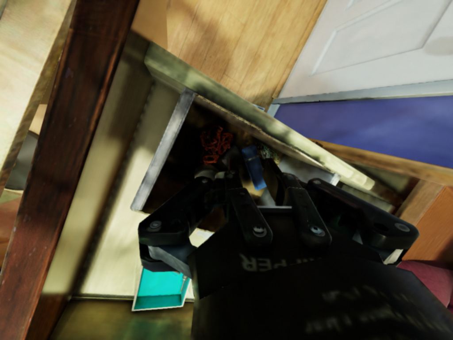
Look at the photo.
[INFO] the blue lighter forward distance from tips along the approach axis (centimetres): 2.4
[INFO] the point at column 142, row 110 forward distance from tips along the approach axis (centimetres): 2.5
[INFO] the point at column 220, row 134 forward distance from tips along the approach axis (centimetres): 1.6
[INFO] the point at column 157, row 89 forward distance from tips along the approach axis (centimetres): 3.4
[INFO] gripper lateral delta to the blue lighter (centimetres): 0.6 right
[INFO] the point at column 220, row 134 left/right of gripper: left
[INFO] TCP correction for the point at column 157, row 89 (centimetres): 9.1 left, 6.9 up
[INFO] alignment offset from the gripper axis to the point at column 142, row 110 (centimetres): 10.6 left, 5.0 up
